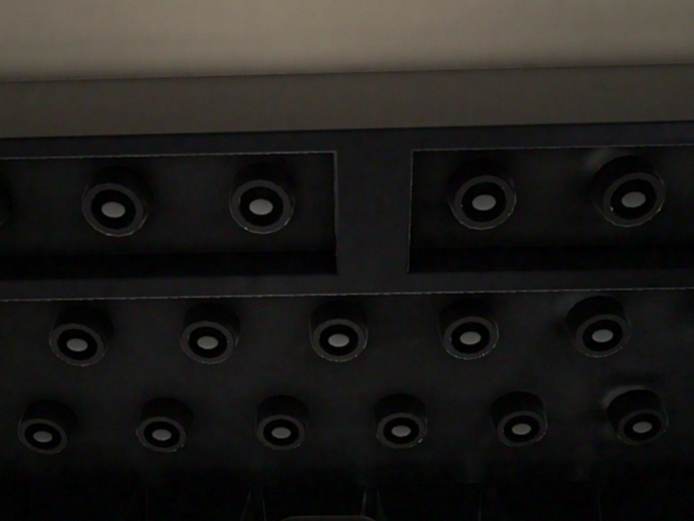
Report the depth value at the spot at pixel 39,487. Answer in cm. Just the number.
14.2
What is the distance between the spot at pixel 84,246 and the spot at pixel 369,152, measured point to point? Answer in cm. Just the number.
4.4
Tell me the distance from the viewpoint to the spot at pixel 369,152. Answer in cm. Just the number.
9.7
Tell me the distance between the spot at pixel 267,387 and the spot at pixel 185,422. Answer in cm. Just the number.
1.4
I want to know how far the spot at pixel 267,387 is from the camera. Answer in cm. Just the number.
12.8
